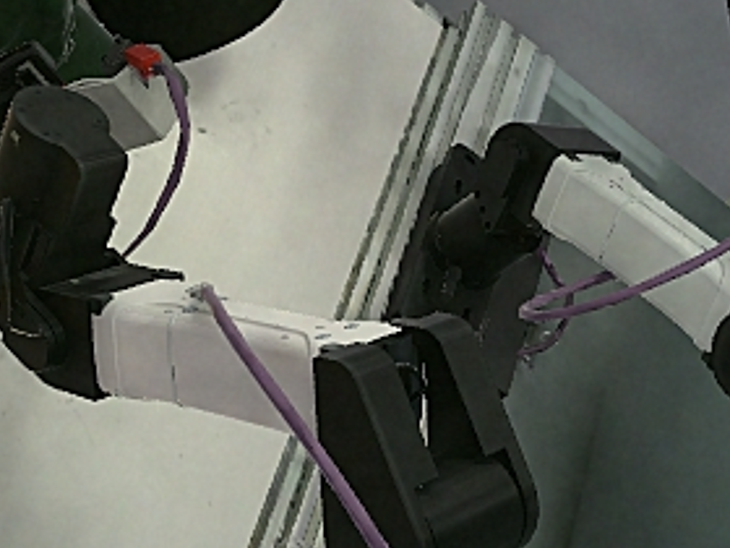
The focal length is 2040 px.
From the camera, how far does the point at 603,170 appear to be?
1.470m

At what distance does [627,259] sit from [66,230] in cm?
46.6

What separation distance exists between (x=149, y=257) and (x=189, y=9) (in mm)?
178

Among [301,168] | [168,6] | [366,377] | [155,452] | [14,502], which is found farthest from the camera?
[301,168]

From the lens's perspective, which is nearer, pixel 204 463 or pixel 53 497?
pixel 53 497

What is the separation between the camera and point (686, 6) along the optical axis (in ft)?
5.720

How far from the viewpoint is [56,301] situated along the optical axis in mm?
1106

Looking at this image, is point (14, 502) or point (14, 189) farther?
point (14, 502)

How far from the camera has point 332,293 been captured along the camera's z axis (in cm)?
151.9

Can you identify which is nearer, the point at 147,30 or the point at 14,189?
the point at 14,189

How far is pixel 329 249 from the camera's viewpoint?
153.8 centimetres

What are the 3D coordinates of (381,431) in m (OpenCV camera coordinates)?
(0.008, 0.073, 0.948)

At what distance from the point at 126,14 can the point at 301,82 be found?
189mm

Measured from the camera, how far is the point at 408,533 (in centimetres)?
94.5

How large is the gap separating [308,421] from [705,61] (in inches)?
34.78

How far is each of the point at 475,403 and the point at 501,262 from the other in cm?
55.8

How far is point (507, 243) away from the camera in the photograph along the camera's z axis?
1.534 meters

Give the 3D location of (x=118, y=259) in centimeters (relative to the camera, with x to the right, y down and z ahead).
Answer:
(-14.1, -0.8, 116.8)

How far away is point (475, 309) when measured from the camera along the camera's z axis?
156.9 cm

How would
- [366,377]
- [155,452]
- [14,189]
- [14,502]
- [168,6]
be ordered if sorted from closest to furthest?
[366,377] → [14,189] → [14,502] → [155,452] → [168,6]

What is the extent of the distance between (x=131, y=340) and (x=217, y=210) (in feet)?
1.366

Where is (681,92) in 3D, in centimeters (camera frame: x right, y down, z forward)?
(27.8, -15.9, 181.2)

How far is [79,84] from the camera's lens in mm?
1208
